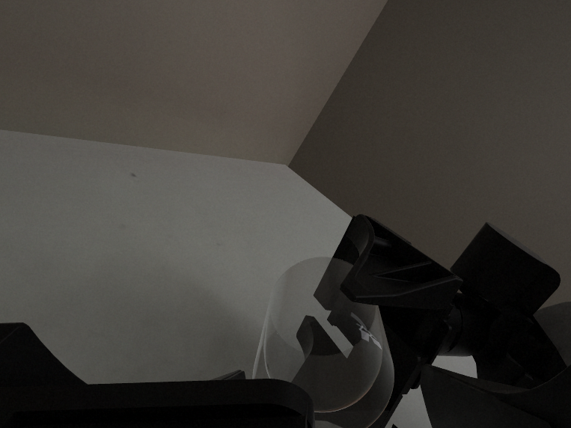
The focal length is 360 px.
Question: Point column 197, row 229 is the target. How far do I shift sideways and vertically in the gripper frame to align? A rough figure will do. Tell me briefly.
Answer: Shift 18 cm left and 10 cm down.

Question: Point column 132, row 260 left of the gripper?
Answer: yes

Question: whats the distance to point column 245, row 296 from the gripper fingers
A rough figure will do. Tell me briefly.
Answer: About 29 cm straight-line.

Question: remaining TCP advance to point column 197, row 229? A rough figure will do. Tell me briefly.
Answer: Point column 197, row 229 is 32 cm ahead.

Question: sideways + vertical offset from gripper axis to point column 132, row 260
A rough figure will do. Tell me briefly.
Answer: Move 20 cm left and 7 cm down.

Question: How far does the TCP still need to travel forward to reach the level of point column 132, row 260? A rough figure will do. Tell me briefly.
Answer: Around 21 cm forward.

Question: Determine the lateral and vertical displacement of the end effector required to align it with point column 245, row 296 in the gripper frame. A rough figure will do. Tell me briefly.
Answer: Move the gripper 10 cm left and 14 cm down.

